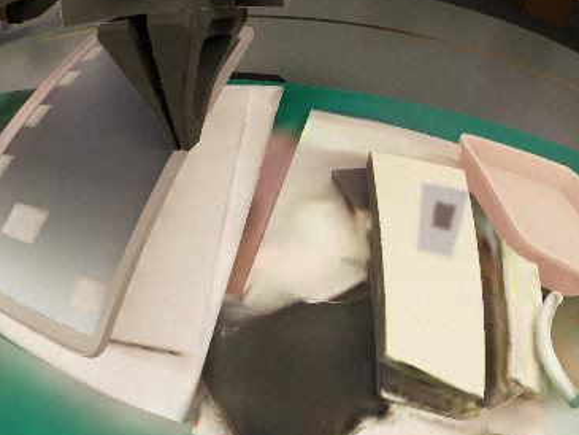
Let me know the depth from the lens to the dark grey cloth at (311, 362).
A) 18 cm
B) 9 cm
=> A) 18 cm
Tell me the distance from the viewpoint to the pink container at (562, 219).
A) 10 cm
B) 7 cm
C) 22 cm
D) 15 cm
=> C) 22 cm
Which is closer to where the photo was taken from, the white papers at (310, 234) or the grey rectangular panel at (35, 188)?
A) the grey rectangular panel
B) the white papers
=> A) the grey rectangular panel
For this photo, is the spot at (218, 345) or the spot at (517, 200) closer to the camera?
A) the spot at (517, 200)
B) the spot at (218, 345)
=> B) the spot at (218, 345)
